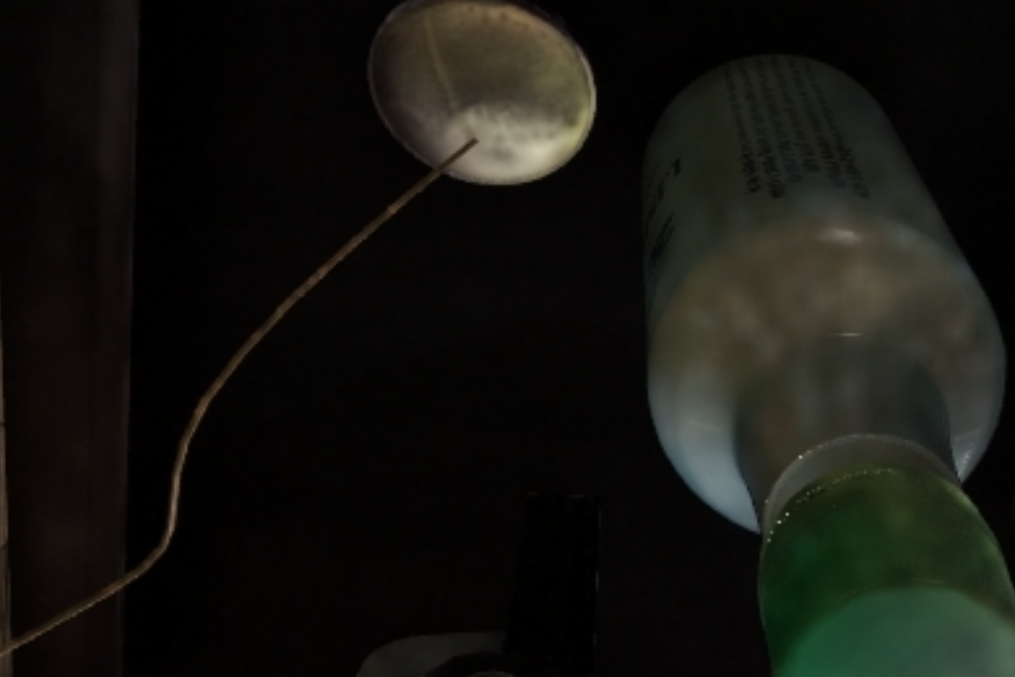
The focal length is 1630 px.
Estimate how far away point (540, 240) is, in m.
0.315
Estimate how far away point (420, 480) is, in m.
0.335
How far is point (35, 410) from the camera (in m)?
0.289
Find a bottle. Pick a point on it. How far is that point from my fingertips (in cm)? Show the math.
Where the fingertips would meet: at (872, 576), depth ≈ 17.0 cm
Bottle: at (818, 350), depth ≈ 19.8 cm
Ahead = object depth - fingertip depth = 19.8 - 17.0 = 2.8 cm
Right of the fingertips ≈ -0.1 cm
Down from the fingertips ≈ -2.3 cm
Distance = √(ahead² + right² + down²) = √(2.8² + (-0.1)² + (-2.3)²) = 3.6 cm
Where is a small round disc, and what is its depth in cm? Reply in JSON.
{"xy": [490, 102], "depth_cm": 27.9}
